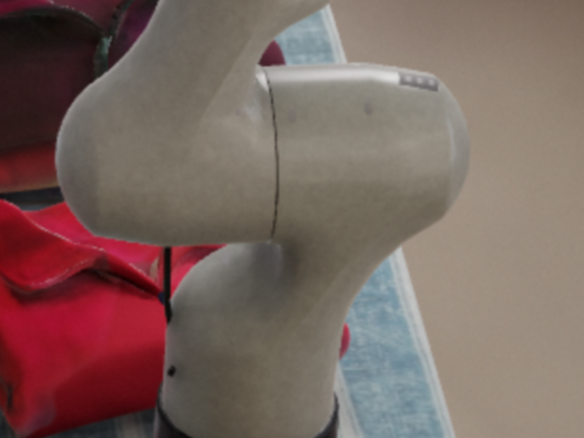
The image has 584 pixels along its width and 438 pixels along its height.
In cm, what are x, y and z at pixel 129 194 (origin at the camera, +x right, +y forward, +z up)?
(-9.9, 292.9, 1.5)

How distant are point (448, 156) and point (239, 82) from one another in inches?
5.60

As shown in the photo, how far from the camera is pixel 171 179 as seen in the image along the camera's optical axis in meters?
2.925

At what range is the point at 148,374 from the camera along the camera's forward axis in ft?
10.895

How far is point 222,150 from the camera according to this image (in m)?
2.925

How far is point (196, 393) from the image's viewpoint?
9.980 ft

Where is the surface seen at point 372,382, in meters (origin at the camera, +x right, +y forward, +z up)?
(0.057, 3.400, -0.115)

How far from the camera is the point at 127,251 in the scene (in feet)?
11.235

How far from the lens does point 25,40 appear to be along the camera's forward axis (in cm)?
352.2

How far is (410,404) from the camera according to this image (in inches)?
133.10

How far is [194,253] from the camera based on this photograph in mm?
3403

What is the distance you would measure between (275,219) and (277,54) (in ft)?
2.014

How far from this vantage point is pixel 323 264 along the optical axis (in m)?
2.979

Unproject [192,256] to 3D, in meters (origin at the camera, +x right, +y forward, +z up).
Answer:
(-0.070, 3.399, -0.027)
